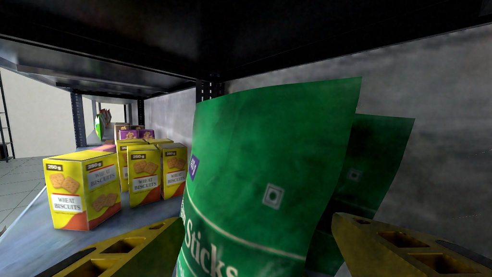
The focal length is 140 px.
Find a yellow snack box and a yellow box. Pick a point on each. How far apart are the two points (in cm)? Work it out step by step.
Yellow snack box: pixel (84, 192), depth ≈ 31.5 cm
Yellow box: pixel (144, 190), depth ≈ 42.9 cm
Difference across the image ≈ 6.1 cm
Depth difference = 42.9 - 31.5 = 11.4 cm
Straight-line distance = √(difference across the image² + depth difference²) = √(6.1² + 11.4²) = 12.9 cm
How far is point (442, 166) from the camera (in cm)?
14.2
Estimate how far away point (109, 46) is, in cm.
23.5
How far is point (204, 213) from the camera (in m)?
0.097
